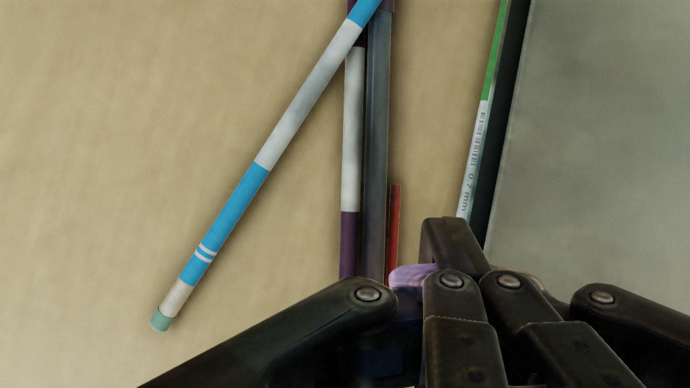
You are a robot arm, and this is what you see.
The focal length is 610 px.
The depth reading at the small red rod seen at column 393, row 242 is two hundred nineteen millimetres.
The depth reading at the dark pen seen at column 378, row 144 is two hundred twelve millimetres.
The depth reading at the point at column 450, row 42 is two hundred twenty-one millimetres.
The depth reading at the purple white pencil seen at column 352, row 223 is two hundred fifteen millimetres.
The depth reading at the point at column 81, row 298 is two hundred twenty millimetres.
